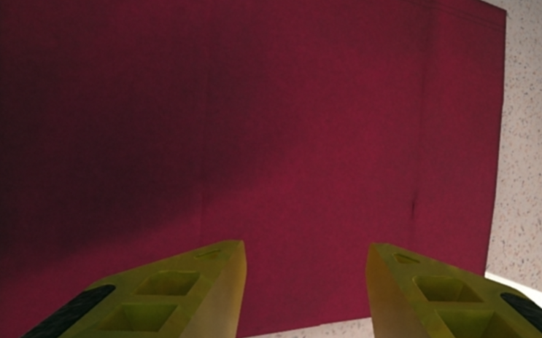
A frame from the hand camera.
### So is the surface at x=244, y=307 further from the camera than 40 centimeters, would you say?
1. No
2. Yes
1. No

